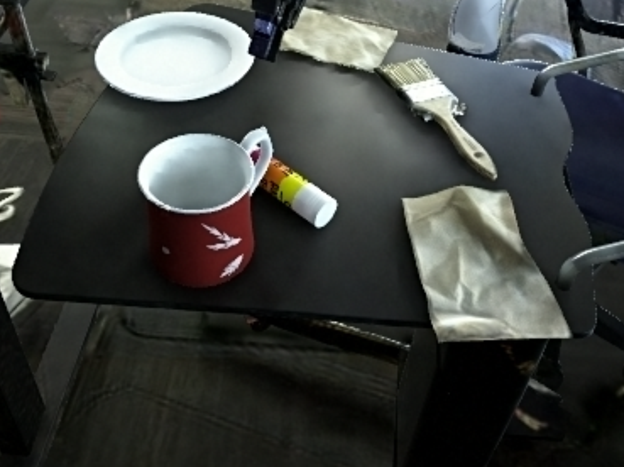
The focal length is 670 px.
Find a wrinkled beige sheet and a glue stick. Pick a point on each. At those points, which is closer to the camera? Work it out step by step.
Wrinkled beige sheet: pixel (469, 296), depth ≈ 56.1 cm
Glue stick: pixel (288, 183), depth ≈ 62.9 cm
Comparison: 56.1 < 62.9
Closer: wrinkled beige sheet
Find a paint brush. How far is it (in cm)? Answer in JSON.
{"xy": [420, 87], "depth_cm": 77.8}
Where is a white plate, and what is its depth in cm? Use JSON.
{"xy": [217, 63], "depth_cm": 82.4}
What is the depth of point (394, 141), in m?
0.725
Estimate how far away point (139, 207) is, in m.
0.640
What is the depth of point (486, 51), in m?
1.026
